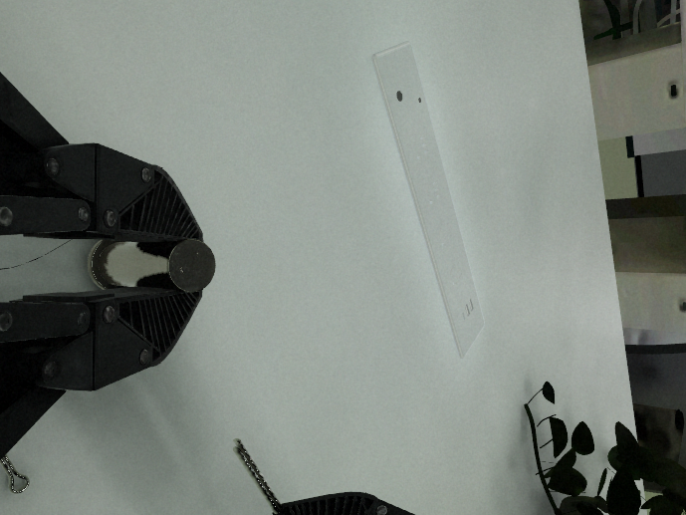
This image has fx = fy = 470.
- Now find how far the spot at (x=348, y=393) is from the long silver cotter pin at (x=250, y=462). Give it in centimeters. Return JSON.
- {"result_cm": 15.4}
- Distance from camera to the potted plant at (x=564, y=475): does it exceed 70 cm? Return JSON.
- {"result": false}
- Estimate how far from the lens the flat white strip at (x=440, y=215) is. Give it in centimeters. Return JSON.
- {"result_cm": 42.4}
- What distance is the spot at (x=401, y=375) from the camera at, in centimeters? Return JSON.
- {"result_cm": 38.4}
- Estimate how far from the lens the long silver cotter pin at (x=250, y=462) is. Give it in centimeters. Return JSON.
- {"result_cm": 18.7}
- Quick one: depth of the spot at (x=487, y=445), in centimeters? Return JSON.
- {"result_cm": 50.8}
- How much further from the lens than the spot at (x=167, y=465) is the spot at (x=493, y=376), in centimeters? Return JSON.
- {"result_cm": 28.8}
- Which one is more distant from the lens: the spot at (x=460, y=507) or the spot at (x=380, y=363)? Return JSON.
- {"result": "spot at (x=460, y=507)"}
